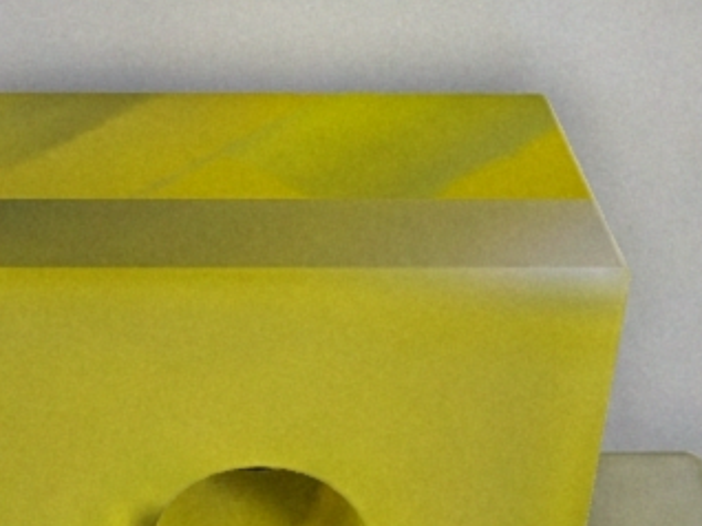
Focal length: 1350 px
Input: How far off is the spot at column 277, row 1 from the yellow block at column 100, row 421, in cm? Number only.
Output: 4.0
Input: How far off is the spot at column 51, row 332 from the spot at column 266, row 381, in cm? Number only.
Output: 1.5
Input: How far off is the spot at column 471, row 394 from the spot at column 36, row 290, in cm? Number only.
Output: 3.1
